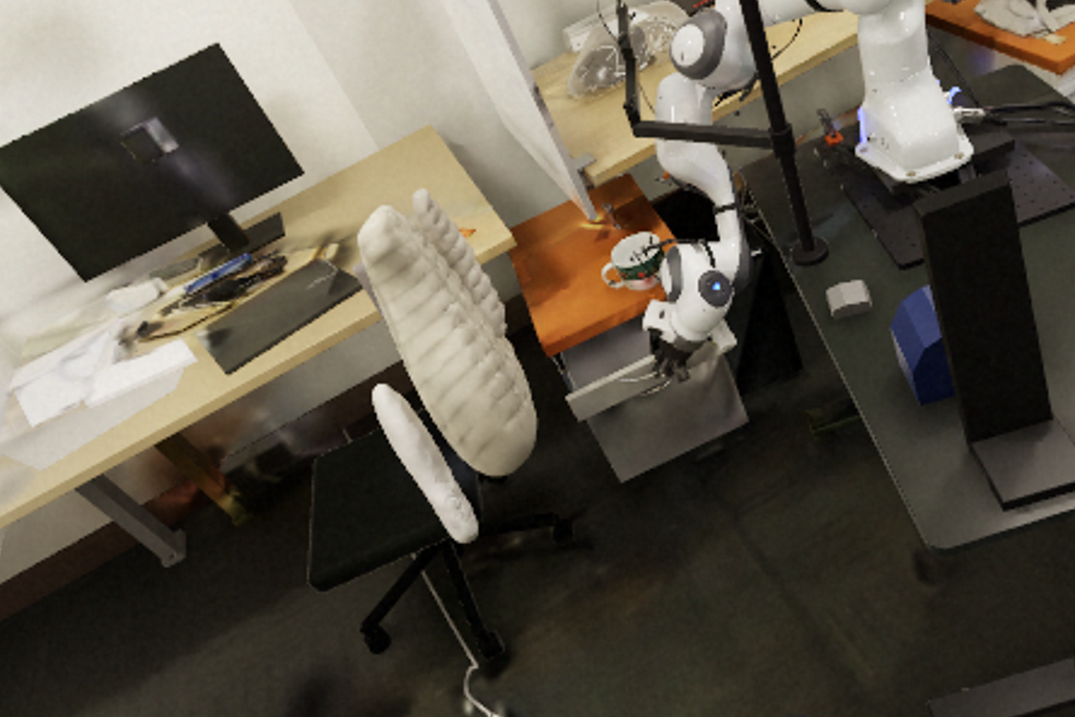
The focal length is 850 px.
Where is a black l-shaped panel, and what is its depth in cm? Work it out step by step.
Location: (984, 387)
Opposite edges: (947, 356), (1035, 331)
Span in the image = sqrt((1035 - 947)^2 + (356 - 331)^2) = 91 px
Physical span: about 10.2 cm
Distance = focal length * physical span / span in the image = 850 * 10.2 / 91 = 95.3 cm
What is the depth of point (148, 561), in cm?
278.0
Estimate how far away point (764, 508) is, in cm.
213.3
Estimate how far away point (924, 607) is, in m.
1.82
